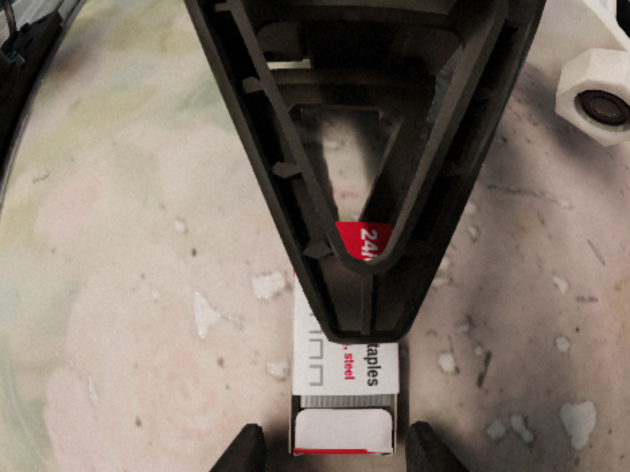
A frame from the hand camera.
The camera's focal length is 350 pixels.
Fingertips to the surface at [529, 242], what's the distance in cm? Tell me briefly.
Estimated at 9.9 centimeters.
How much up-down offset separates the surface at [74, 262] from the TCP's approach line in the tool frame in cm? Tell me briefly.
3.5 centimeters up relative to the gripper axis.
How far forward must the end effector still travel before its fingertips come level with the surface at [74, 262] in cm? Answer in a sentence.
I'd say 4.5 centimeters.
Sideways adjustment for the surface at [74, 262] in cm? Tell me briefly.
Close to 10.5 centimeters to the left.
